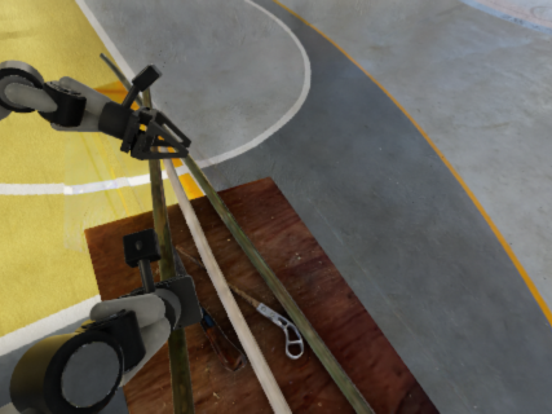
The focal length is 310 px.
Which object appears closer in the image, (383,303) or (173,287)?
(173,287)

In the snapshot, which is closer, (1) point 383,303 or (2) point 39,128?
(1) point 383,303

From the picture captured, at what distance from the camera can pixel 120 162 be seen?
1.786m

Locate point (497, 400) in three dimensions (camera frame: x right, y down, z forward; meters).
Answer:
(0.922, 0.805, 1.315)

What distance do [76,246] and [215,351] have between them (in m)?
1.149

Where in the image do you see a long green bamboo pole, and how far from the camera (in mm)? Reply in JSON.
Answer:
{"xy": [261, 267], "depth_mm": 707}

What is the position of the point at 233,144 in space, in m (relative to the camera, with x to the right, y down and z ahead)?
(-0.280, -0.412, 2.057)

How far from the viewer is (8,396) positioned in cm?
104.2

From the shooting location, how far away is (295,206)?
5.925 ft

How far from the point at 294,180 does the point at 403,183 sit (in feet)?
2.509

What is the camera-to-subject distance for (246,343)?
59.3 centimetres

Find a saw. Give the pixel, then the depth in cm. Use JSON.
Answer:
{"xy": [291, 325], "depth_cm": 64.9}

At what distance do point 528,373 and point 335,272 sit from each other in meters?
1.318

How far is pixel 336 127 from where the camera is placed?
238.9 cm

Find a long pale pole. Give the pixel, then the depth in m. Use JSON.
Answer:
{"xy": [247, 344], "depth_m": 0.592}

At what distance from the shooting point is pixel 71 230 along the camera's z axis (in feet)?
4.800

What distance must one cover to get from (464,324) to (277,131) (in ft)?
5.213

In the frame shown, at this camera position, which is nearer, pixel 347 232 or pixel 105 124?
pixel 105 124

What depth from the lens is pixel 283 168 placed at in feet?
6.531

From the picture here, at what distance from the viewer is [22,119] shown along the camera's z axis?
6.116 ft

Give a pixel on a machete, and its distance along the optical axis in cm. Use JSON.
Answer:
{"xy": [225, 356], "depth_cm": 57.6}
